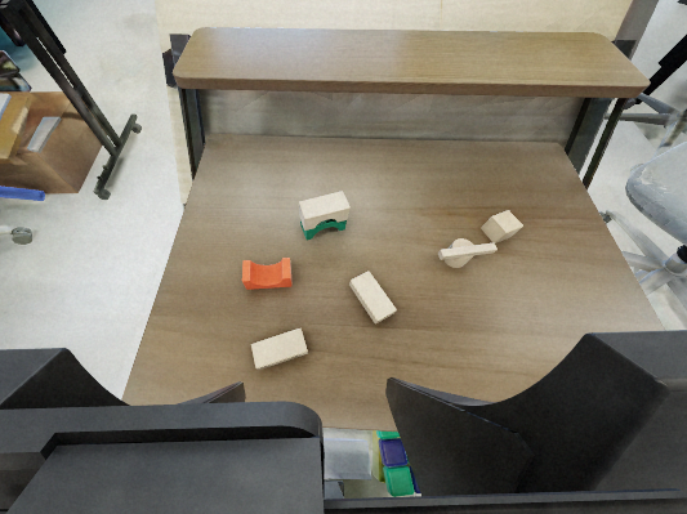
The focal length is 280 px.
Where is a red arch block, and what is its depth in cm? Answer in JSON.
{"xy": [277, 276], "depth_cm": 36.0}
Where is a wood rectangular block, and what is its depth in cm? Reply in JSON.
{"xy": [374, 303], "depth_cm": 34.1}
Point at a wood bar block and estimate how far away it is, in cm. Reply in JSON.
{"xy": [446, 253], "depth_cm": 34.5}
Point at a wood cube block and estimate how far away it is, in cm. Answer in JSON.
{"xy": [504, 226], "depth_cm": 37.7}
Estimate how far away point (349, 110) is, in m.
0.49
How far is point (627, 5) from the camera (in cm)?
41.7
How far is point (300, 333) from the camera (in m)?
0.32
